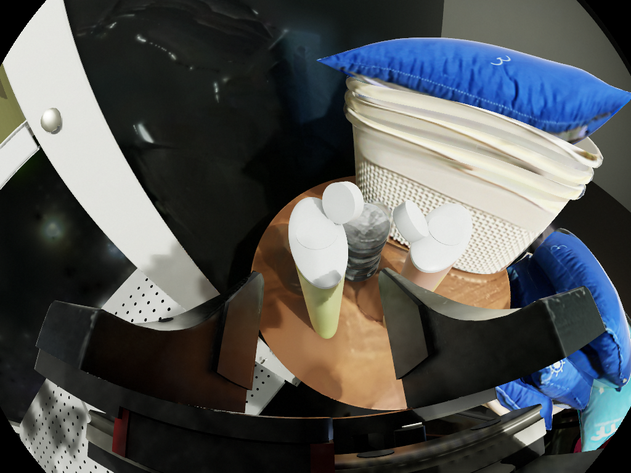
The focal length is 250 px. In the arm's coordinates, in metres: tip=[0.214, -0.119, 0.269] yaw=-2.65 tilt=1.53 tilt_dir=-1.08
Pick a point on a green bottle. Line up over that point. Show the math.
Green bottle: pixel (328, 243)
Where the gripper would land: (327, 356)
Gap right in the image ≈ 0.007 m
Gap up in the image ≈ 0.057 m
Image right, in the arm's axes = (cos(yaw), sin(yaw)) = (cos(-2.65), sin(-2.65)) = (-0.882, -0.472)
Image up, in the arm's axes = (-sin(yaw), cos(yaw)) = (0.472, -0.882)
Move = gap right · image right + gap up · image up = 0.007 · (-0.882, -0.472) + 0.057 · (0.472, -0.882) = (0.021, -0.054) m
Target = tip + move = (0.214, -0.119) + (0.021, -0.054) = (0.235, -0.173) m
Distance to move = √(0.021² + (-0.054)²) = 0.058 m
Already lined up (within 0.02 m)? 0.058 ≥ 0.02, so no
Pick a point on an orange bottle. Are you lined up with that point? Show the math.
Orange bottle: pixel (432, 247)
Where the gripper would land: (327, 356)
Gap right in the image ≈ 0.100 m
Gap up in the image ≈ 0.047 m
Image right, in the arm's axes = (cos(yaw), sin(yaw)) = (cos(-2.65), sin(-2.65)) = (-0.882, -0.472)
Image up, in the arm's axes = (-sin(yaw), cos(yaw)) = (0.472, -0.882)
Move = gap right · image right + gap up · image up = 0.100 · (-0.882, -0.472) + 0.047 · (0.472, -0.882) = (-0.066, -0.089) m
Target = tip + move = (0.214, -0.119) + (-0.066, -0.089) = (0.148, -0.208) m
Distance to move = √((-0.066)² + (-0.089)²) = 0.111 m
Lined up (within 0.02 m)? 0.111 ≥ 0.02, so no
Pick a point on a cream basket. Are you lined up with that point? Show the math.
Cream basket: pixel (461, 140)
Where the gripper would land: (327, 356)
Gap right in the image ≈ 0.165 m
Gap up in the image ≈ 0.152 m
Image right, in the arm's axes = (cos(yaw), sin(yaw)) = (cos(-2.65), sin(-2.65)) = (-0.882, -0.472)
Image up, in the arm's axes = (-sin(yaw), cos(yaw)) = (0.472, -0.882)
Move = gap right · image right + gap up · image up = 0.165 · (-0.882, -0.472) + 0.152 · (0.472, -0.882) = (-0.074, -0.212) m
Target = tip + move = (0.214, -0.119) + (-0.074, -0.212) = (0.140, -0.331) m
Distance to move = √((-0.074)² + (-0.212)²) = 0.225 m
Lined up (within 0.02 m)? 0.225 ≥ 0.02, so no
